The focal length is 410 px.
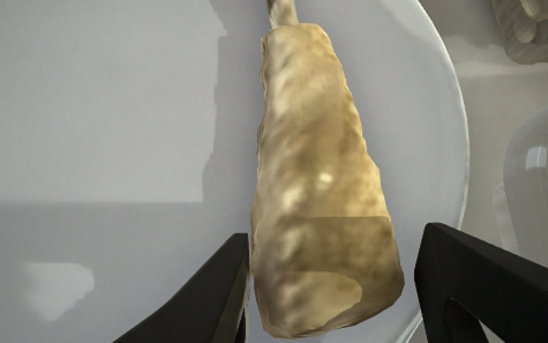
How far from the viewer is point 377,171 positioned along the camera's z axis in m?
0.088

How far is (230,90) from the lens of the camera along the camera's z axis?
10.5 centimetres

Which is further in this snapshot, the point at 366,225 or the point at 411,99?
the point at 411,99

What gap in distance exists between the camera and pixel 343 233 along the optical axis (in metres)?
0.082

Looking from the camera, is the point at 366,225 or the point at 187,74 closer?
the point at 366,225

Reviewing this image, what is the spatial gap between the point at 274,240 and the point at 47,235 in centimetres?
5.4

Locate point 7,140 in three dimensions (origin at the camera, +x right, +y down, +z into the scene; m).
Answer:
(-0.065, -0.007, 0.101)

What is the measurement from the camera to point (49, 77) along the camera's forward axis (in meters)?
0.106

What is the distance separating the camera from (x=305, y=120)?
90 mm

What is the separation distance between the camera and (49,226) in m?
0.095

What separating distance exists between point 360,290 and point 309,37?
58mm

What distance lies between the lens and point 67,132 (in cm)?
10.2

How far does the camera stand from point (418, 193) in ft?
0.321

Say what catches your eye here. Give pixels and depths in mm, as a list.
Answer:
- shrimp (312, 231): 82 mm

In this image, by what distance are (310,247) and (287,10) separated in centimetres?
5.6

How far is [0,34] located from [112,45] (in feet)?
0.097

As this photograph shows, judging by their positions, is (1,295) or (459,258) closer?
(459,258)

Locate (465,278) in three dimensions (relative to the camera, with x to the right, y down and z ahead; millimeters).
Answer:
(29, 17, 62)
